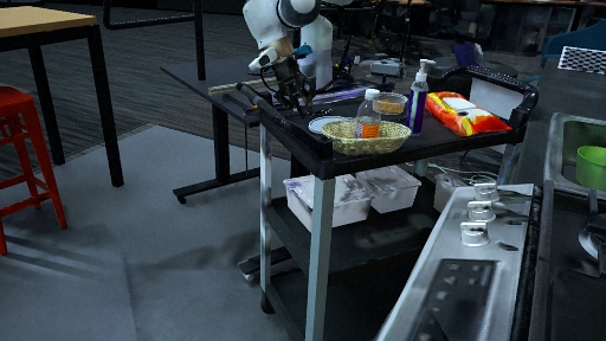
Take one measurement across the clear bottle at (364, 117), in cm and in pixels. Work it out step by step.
Physical size: about 6.2 cm
Opposite edges: (356, 116), (380, 120)
Apparent size = sqrt((380 - 356)^2 + (120 - 116)^2) = 24 px
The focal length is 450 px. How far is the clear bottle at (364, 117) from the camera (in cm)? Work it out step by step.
Distance = focal length * physical size / apparent size = 450 * 6.2 / 24 = 116.2 cm
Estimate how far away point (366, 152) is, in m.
1.123
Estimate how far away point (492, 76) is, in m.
1.483
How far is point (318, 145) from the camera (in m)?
1.041
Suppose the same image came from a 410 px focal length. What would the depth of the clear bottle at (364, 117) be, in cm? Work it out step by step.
Distance = focal length * physical size / apparent size = 410 * 6.2 / 24 = 105.9 cm
